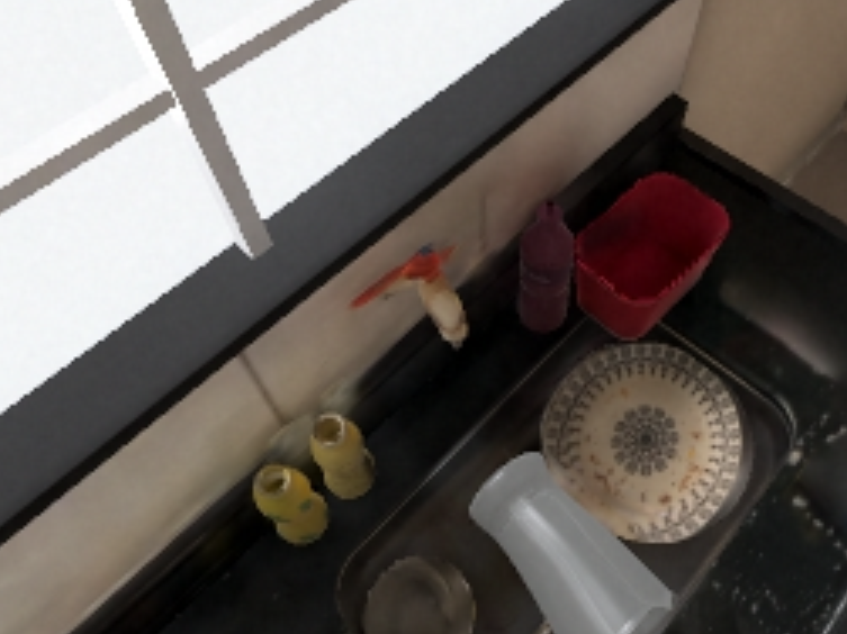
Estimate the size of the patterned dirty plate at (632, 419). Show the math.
Real size: about 26.8 cm
Edge pixels: (572, 364), (724, 517)
Apparent size = sqrt((724 - 572)^2 + (517 - 364)^2) = 216 px
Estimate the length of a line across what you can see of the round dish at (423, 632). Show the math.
Real size: about 13.3 cm
Edge pixels: (364, 615), (475, 615)
Apparent size = 475 - 364 = 111 px
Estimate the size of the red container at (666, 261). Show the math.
Real size: about 21.6 cm
Edge pixels: (584, 311), (703, 192)
Apparent size = sqrt((703 - 584)^2 + (311 - 192)^2) = 168 px
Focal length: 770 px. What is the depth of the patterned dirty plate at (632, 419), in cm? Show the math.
Distance from the camera = focal length * real size / apparent size = 770 * 26.8 / 216 = 95.5 cm
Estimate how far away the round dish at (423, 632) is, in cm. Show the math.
Distance from the camera = focal length * real size / apparent size = 770 * 13.3 / 111 = 92.3 cm
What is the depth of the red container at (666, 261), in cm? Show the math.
Distance from the camera = focal length * real size / apparent size = 770 * 21.6 / 168 = 99.0 cm
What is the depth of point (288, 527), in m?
0.809
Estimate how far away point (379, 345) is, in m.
0.864
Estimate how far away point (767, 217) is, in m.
1.113
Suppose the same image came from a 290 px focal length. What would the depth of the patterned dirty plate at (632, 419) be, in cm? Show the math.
Distance from the camera = focal length * real size / apparent size = 290 * 26.8 / 216 = 36.0 cm
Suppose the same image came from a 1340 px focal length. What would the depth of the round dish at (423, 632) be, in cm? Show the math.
Distance from the camera = focal length * real size / apparent size = 1340 * 13.3 / 111 = 160.6 cm
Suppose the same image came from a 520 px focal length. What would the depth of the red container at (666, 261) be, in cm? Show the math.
Distance from the camera = focal length * real size / apparent size = 520 * 21.6 / 168 = 66.9 cm
